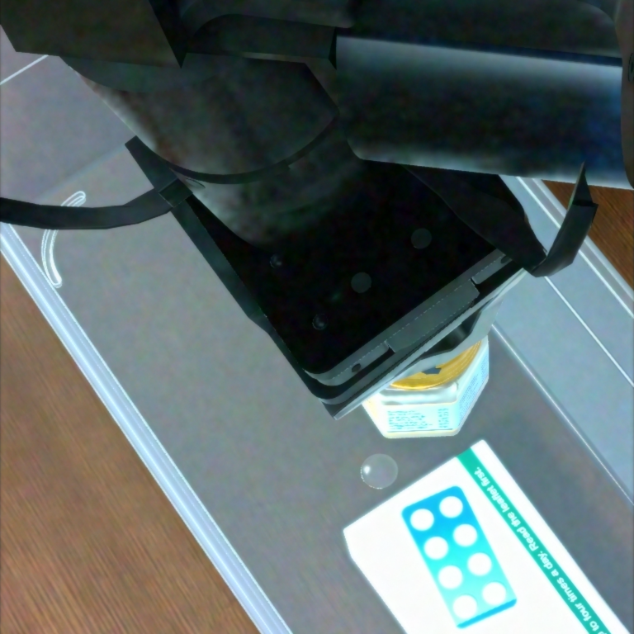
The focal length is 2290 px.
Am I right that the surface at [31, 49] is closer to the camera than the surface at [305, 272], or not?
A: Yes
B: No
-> A
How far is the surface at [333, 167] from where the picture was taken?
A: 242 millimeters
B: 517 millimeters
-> B
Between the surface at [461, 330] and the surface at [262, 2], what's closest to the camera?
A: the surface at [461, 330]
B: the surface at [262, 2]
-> B
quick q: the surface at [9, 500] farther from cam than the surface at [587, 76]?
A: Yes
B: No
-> A
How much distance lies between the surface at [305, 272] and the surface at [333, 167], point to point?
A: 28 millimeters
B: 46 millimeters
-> B
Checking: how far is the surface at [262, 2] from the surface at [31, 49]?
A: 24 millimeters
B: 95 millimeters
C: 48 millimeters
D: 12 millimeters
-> C
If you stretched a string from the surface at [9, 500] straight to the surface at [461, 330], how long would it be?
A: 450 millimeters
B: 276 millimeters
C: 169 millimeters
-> C
